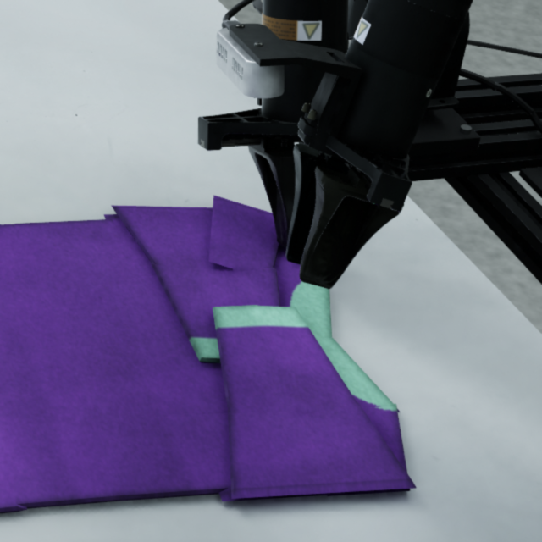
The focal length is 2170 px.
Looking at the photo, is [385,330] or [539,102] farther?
[539,102]

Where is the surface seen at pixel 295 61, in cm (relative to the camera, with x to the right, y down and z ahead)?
(1.5, -12.2, 125.9)

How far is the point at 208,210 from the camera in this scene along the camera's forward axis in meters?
1.51

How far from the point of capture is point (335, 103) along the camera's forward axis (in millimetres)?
1282

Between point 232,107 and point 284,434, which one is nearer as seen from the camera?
point 284,434

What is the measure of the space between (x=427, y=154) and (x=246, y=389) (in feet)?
1.33

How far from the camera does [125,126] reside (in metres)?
1.62

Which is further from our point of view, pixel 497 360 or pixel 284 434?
pixel 497 360

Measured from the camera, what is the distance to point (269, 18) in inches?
56.45

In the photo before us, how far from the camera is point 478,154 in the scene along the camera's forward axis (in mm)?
1726

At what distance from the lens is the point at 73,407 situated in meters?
1.30

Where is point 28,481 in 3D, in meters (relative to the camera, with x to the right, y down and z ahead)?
(-0.139, 0.120, 1.238)

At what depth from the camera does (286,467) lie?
4.203ft

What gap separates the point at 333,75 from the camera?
1285 millimetres

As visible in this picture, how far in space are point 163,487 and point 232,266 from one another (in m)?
0.24

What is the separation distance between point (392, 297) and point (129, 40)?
0.39m

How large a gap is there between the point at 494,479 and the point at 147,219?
0.32m
